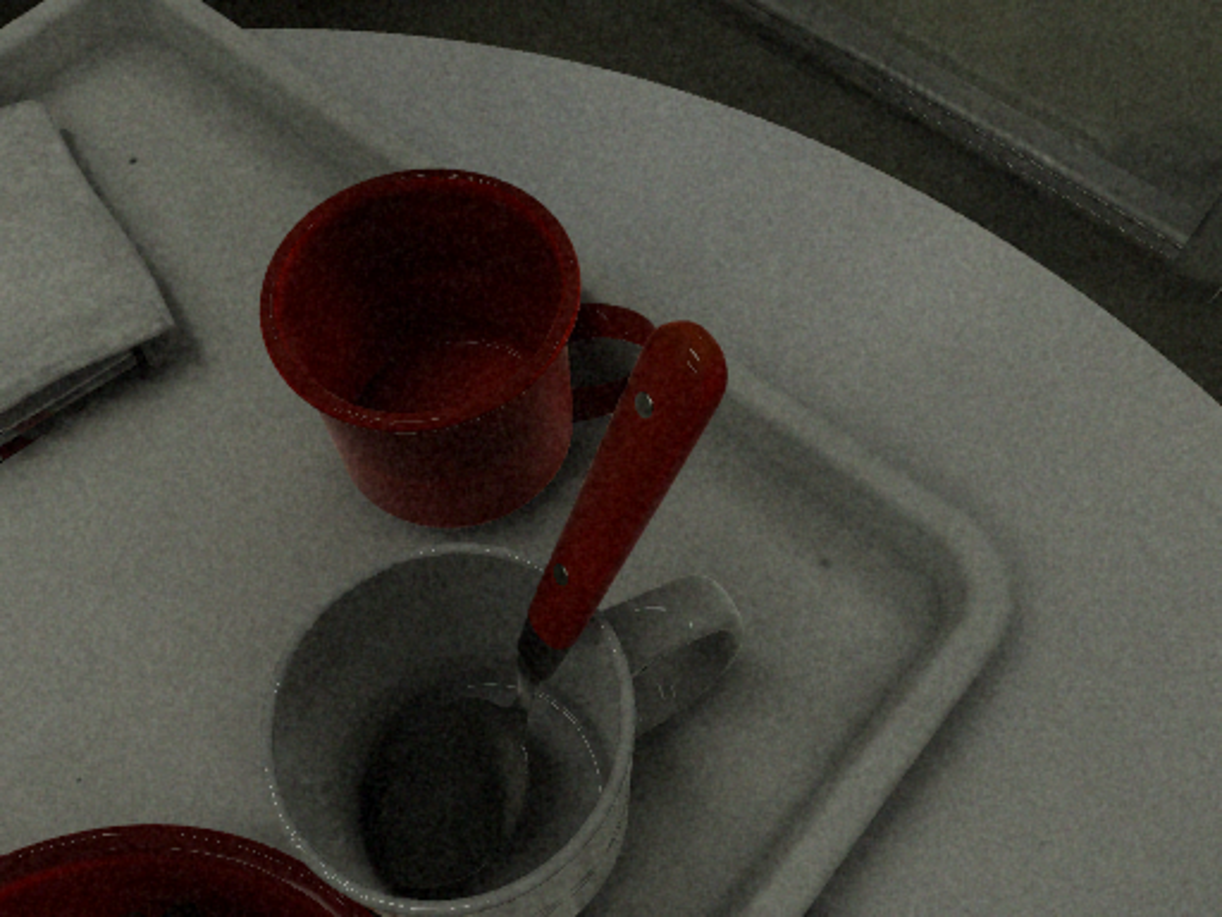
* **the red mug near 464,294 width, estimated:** 10.9 cm
